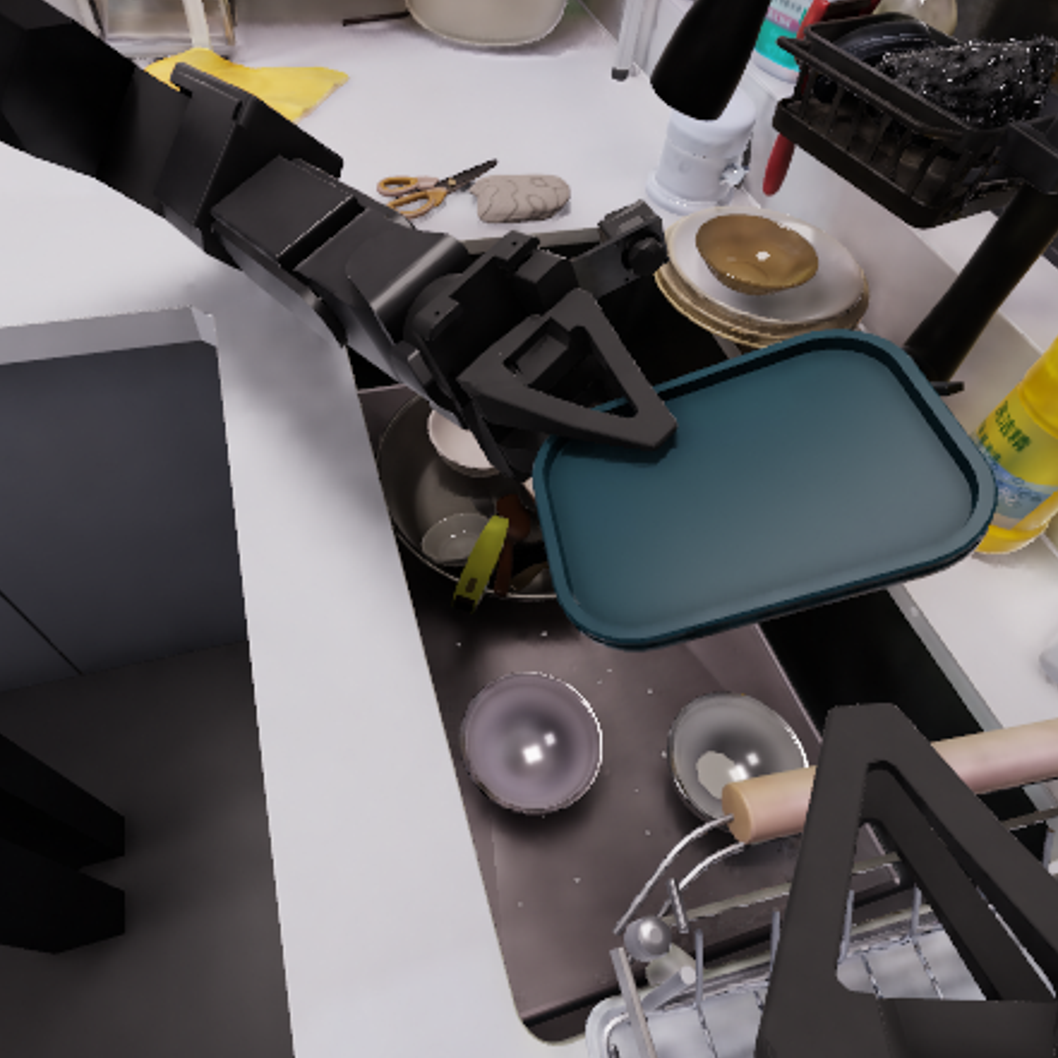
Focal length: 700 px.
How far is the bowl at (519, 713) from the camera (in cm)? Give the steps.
Physical size ≈ 11.9 cm
Opposite edges: (531, 671), (531, 815)
Size in pixels = 815 − 671 = 144 px
Distance = focal length × physical size / size in pixels = 700 × 11.9 / 144 = 57.8 cm
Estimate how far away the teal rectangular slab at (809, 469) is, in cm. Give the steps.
Physical size ≈ 14.3 cm
Opposite edges: (544, 542), (964, 428)
Size in pixels = √((964 − 544)² + (542 − 428)²) = 435 px
Distance = focal length × physical size / size in pixels = 700 × 14.3 / 435 = 23.0 cm
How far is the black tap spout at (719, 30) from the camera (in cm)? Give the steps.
Physical size ≈ 4.1 cm
Opposite edges: (686, 14), (753, 47)
Size in pixels = √((753 − 686)² + (47 − 14)²) = 75 px
Distance = focal length × physical size / size in pixels = 700 × 4.1 / 75 = 38.3 cm
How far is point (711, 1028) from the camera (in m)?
0.348
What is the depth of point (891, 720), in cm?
15.9
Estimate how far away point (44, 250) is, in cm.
68.2
